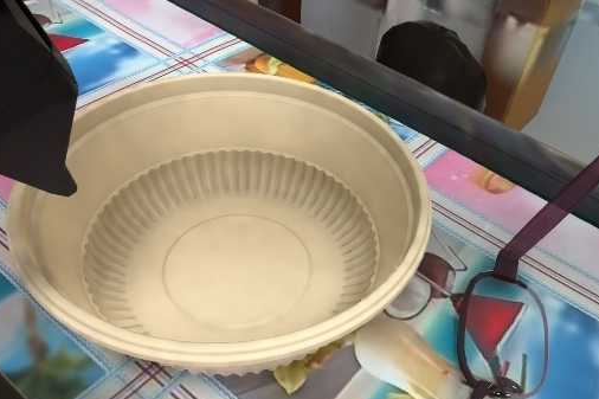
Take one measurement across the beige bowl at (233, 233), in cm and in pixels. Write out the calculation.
True span ≈ 13.8 cm
Edge pixels: (5, 224), (431, 224)
Span in the image = 431 - 5 = 426 px
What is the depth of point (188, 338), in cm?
20.8
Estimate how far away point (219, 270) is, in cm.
23.0
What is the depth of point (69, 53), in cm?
33.2
